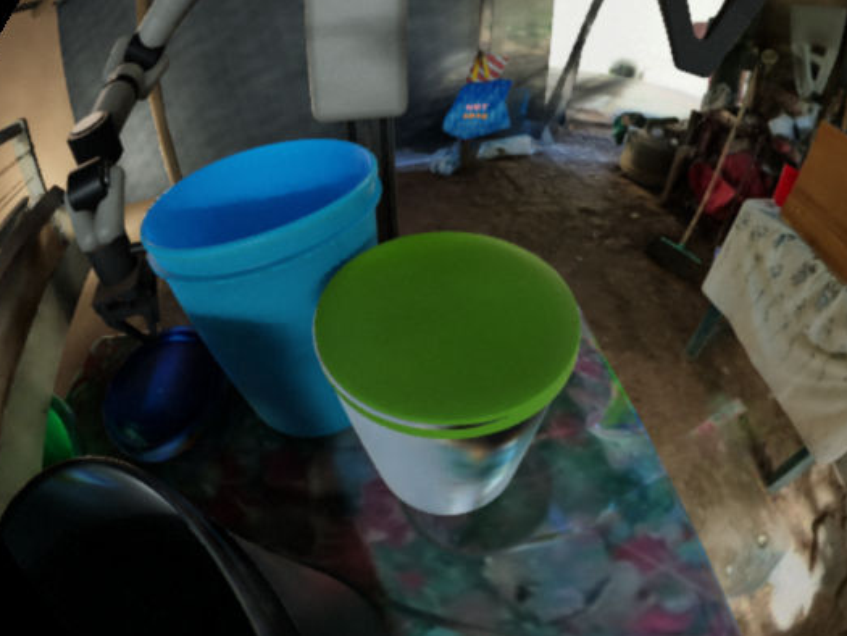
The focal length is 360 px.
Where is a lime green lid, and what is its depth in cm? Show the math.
Pixel: (465, 322)
Opposite edges: (314, 334), (580, 334)
Size in the image = 580 - 314 = 266 px
Physical size ≈ 12.5 cm
Distance from the camera = focal length × physical size / size in the image = 360 × 12.5 / 266 = 16.9 cm
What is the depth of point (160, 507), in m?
0.098
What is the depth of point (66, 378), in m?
1.034
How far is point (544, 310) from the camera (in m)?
0.177
